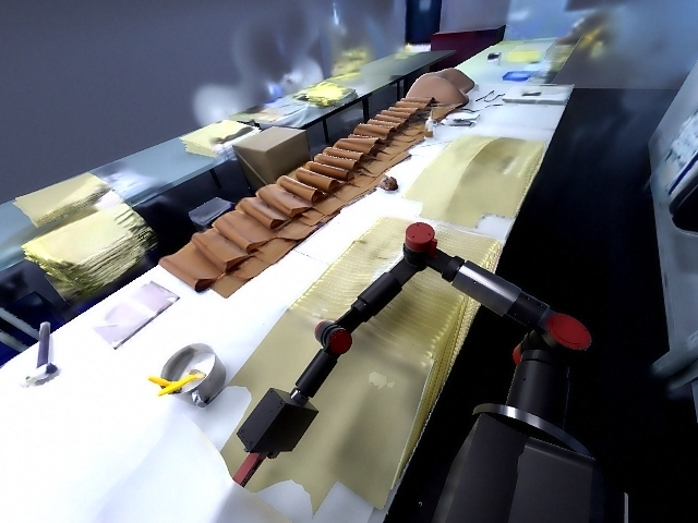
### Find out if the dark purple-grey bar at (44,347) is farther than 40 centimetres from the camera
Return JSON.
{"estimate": true}

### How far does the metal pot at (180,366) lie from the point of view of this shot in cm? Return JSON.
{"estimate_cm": 75.6}

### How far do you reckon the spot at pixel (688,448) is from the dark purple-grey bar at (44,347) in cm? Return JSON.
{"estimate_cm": 239.7}

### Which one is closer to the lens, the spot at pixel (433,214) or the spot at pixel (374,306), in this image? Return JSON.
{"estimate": "spot at pixel (374,306)"}

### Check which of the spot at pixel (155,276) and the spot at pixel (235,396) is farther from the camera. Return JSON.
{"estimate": "spot at pixel (155,276)"}

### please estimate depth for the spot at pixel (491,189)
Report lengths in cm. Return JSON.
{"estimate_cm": 128.8}

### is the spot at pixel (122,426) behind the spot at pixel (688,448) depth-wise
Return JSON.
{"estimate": false}

